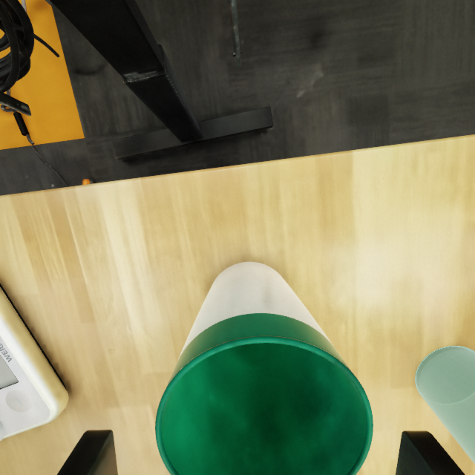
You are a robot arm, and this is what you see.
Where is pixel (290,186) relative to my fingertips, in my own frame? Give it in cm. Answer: 3.3 centimetres right / 8.4 centimetres up / 9.6 centimetres forward
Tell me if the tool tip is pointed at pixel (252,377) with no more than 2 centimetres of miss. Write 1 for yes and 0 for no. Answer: 0
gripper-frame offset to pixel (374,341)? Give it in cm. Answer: 11.0 centimetres right / 4.3 centimetres down / 9.4 centimetres forward
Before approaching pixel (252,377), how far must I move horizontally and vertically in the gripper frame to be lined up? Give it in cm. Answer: 0.4 centimetres right / 3.7 centimetres down
